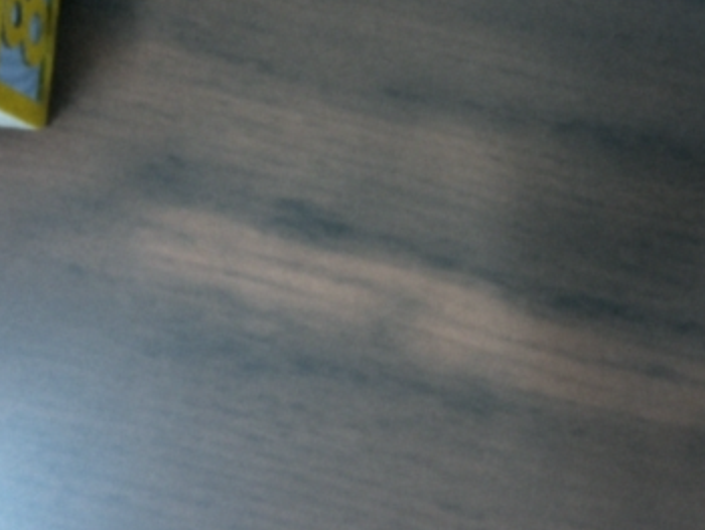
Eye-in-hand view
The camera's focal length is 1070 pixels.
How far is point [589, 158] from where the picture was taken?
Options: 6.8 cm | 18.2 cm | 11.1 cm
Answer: 18.2 cm
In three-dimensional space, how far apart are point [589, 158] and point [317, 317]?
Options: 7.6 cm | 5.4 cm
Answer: 5.4 cm
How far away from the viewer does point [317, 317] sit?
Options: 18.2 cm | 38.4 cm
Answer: 18.2 cm
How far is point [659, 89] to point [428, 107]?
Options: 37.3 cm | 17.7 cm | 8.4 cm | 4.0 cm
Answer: 4.0 cm
